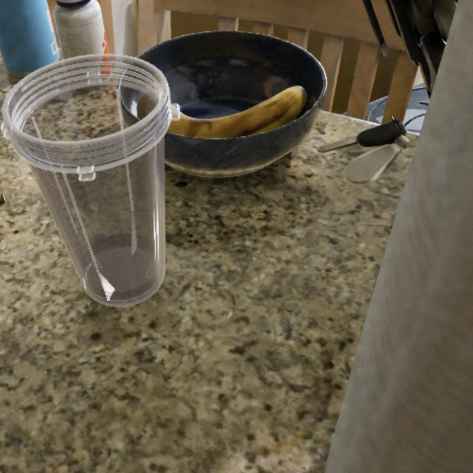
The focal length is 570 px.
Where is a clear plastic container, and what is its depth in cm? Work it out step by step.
Pixel: (117, 220)
Endpoints: (59, 61), (165, 259)
Apparent span = sqrt((165 - 59)^2 + (259 - 61)^2) = 225 px
Real span: about 15.1 cm
Depth = focal length * real span / apparent span = 570 * 15.1 / 225 = 38.3 cm
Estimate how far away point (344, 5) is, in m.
0.639
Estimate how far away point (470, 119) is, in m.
0.125
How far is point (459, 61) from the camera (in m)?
0.128
